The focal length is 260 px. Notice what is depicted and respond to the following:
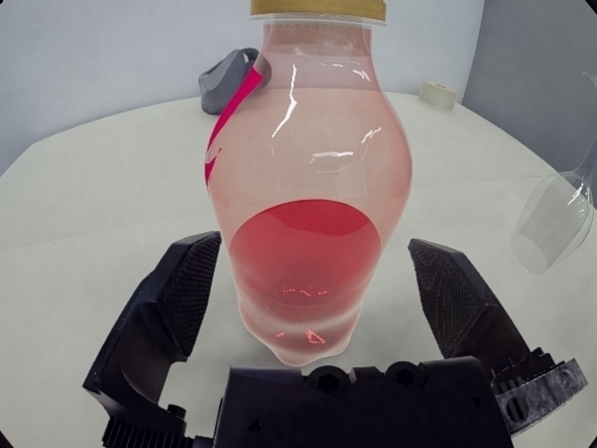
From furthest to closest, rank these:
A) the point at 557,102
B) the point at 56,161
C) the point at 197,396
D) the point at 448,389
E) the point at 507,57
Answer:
1. the point at 507,57
2. the point at 557,102
3. the point at 56,161
4. the point at 197,396
5. the point at 448,389

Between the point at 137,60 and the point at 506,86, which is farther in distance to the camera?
the point at 506,86

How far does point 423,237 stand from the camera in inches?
7.63

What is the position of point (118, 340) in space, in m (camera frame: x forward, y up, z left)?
(0.042, -0.025, 0.039)

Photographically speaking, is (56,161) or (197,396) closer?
(197,396)

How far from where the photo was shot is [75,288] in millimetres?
138

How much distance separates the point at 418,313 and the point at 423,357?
0.030 meters

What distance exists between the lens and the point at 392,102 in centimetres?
49.6

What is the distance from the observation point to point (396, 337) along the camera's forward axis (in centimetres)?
13.3

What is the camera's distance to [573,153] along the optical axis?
353mm

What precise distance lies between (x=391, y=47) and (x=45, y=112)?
873 millimetres

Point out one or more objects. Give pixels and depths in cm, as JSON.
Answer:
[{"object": "bottle", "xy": [316, 104], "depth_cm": 4.6}, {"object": "wine glass", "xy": [541, 224], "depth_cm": 14.3}, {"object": "tape roll", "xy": [434, 97], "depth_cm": 50.0}]

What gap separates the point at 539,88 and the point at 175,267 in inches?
32.52

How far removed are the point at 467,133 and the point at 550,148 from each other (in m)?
0.324

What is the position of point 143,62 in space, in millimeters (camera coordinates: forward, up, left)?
(396, 342, 327)

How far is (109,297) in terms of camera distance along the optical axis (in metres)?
0.138

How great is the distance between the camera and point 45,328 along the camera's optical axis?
0.358 ft

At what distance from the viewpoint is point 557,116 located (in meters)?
0.368
